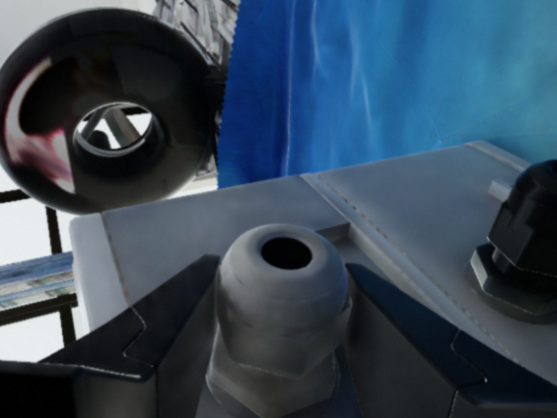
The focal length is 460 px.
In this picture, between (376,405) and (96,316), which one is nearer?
(376,405)

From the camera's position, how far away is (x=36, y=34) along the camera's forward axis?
39.8 cm

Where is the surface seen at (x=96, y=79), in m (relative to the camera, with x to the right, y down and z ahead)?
(-0.172, -0.122, 0.414)

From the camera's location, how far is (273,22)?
1.285 feet

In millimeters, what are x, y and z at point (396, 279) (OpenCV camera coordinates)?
(37, 22, 152)

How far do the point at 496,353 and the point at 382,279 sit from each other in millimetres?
31

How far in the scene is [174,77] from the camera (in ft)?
1.482

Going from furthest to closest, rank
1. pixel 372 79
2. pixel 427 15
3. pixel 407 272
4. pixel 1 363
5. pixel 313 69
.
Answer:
pixel 313 69
pixel 372 79
pixel 427 15
pixel 407 272
pixel 1 363

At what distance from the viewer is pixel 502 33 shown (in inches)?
8.56

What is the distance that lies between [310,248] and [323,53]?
0.887 feet

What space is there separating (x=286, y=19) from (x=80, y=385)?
38.9 centimetres

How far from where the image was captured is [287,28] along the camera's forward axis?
387mm

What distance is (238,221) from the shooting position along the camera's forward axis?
0.164 meters

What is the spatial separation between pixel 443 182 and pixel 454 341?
0.446 feet

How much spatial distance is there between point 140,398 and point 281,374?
0.046 metres

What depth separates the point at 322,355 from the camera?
99 mm

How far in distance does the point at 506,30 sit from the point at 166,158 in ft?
1.227

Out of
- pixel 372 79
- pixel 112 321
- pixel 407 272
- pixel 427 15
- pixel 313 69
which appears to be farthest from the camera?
pixel 313 69

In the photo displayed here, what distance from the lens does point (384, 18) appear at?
27.1cm

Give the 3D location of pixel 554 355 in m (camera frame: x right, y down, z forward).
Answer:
(0.072, 0.038, 0.131)

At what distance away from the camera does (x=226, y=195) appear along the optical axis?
178 millimetres

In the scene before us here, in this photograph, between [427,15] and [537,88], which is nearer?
[537,88]

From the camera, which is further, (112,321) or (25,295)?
(25,295)
